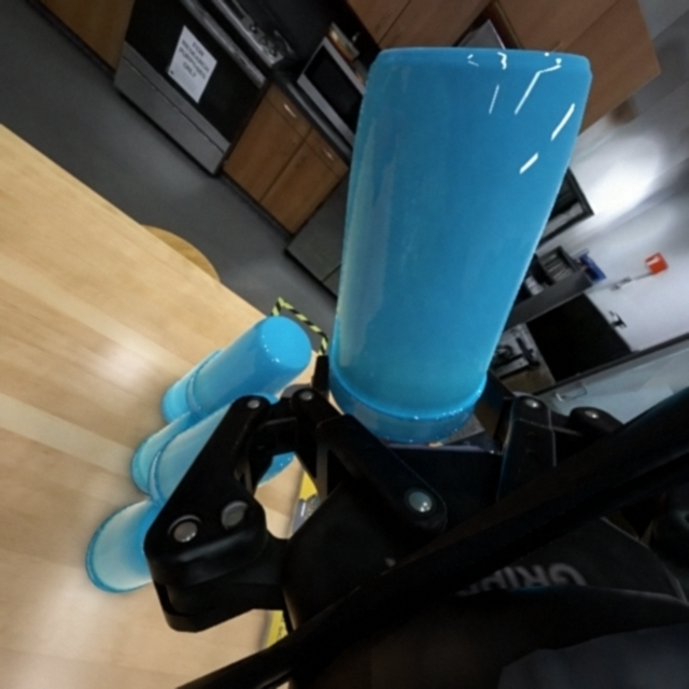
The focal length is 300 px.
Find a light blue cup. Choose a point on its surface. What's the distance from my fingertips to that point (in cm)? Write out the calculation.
Where the fingertips would meet: pixel (395, 367), depth ≈ 16.8 cm
Light blue cup: pixel (474, 135), depth ≈ 6.2 cm
Forward = object depth − fingertip depth = 6.2 − 16.8 = -10.6 cm
Right of the fingertips ≈ -0.1 cm
Down from the fingertips ≈ -5.6 cm
Total distance = √(forward² + right² + down²) = √((-10.6)² + (-0.1)² + (-5.6)²) = 12.0 cm
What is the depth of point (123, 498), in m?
0.31
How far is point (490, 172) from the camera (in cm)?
6.5
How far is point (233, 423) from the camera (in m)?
0.10
